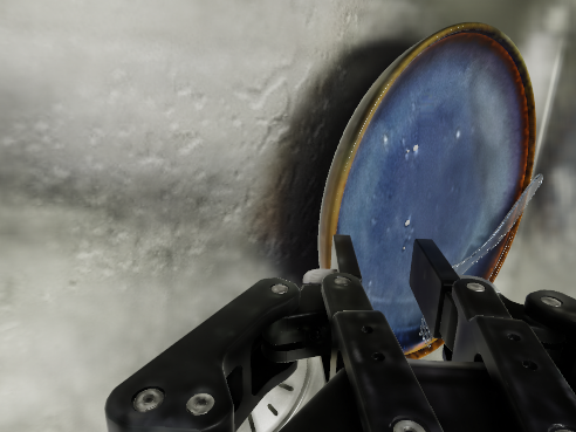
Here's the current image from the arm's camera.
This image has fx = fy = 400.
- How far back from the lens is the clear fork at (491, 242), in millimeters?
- 309 millimeters
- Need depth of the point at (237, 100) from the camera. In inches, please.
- 7.0 inches
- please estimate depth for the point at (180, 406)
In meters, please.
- 0.075 meters
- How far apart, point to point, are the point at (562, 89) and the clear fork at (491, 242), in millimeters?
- 139 millimeters
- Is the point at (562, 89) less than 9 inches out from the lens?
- No
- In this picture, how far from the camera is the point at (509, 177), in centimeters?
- 32.2 centimeters
